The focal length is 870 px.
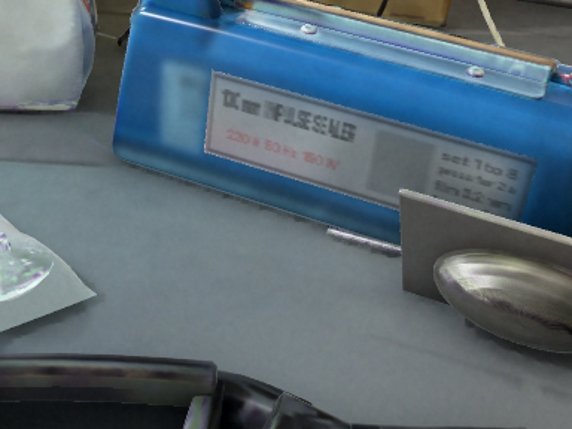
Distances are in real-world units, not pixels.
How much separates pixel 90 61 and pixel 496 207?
228mm

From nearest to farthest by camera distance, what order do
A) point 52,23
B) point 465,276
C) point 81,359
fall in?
point 81,359 < point 465,276 < point 52,23

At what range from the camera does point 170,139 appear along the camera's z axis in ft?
1.28

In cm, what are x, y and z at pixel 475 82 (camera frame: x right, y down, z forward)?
(7.3, -5.1, 33.2)

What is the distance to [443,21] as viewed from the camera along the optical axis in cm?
61.9

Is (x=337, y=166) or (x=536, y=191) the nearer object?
(x=536, y=191)

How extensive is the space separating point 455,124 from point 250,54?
0.09 meters

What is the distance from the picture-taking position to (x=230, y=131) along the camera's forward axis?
37.7 cm

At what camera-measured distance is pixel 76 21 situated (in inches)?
16.46

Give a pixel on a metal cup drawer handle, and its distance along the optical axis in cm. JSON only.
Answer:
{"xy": [566, 310], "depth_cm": 29.8}

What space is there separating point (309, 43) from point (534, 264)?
12.7 cm

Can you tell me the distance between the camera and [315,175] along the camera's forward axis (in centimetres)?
36.9

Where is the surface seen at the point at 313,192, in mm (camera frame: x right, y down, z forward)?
(12, -9, 372)

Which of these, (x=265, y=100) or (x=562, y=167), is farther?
(x=265, y=100)

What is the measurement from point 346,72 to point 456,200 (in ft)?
0.22

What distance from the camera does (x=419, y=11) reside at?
2.021 ft

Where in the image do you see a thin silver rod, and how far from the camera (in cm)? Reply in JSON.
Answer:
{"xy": [364, 240], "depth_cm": 36.6}

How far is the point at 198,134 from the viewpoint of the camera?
15.13 inches

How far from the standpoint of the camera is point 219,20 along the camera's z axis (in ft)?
1.20
